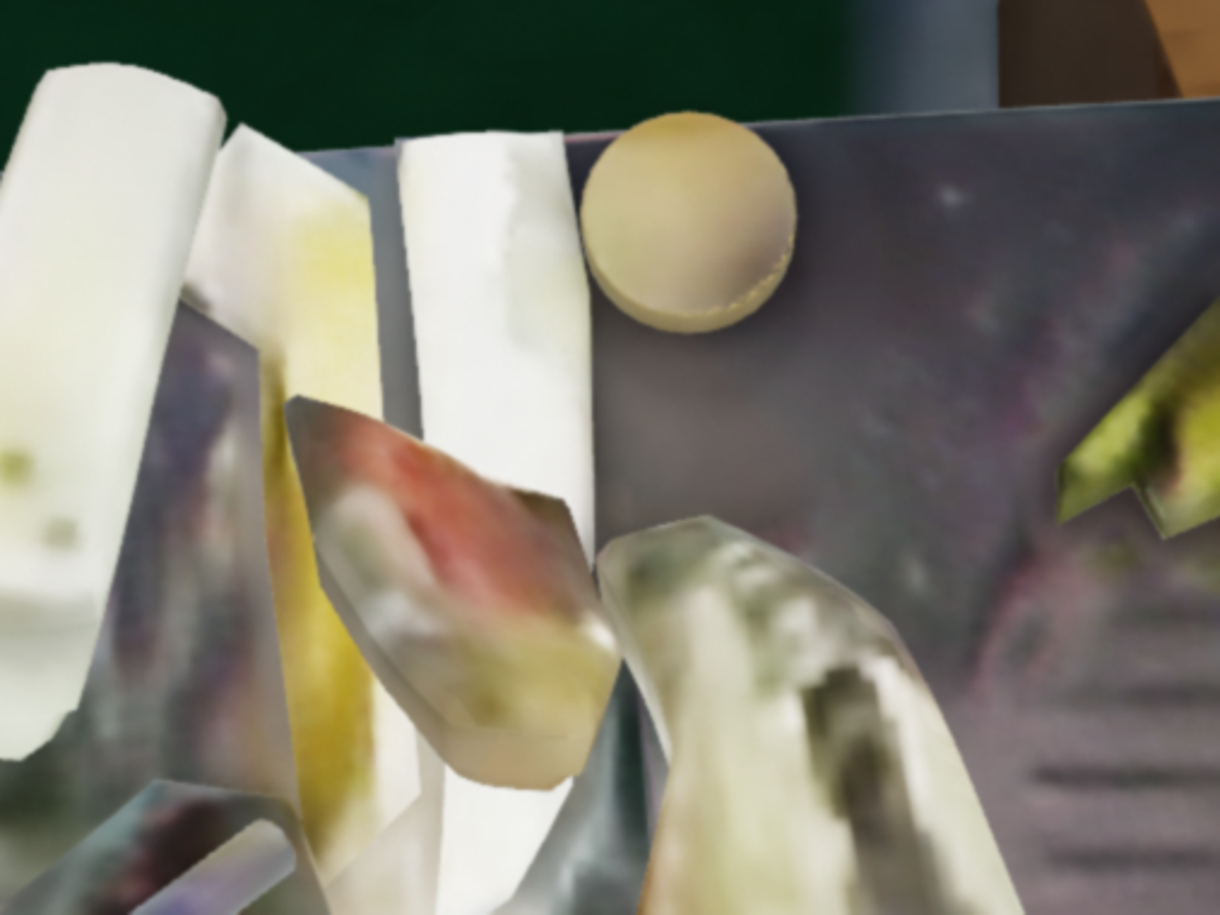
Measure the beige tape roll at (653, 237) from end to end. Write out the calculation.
Physical size ≈ 6.1 cm
Edge pixels: (688, 113), (688, 331)
Size in pixels = 331 − 113 = 218 px
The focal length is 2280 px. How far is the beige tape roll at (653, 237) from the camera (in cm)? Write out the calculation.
Depth = focal length × physical size / size in pixels = 2280 × 6.1 / 218 = 63.8 cm
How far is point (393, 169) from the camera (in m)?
0.663
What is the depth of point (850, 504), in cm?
62.8
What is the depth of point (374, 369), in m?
0.649
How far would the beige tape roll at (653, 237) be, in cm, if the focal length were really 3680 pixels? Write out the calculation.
Depth = focal length × physical size / size in pixels = 3680 × 6.1 / 218 = 103.0 cm
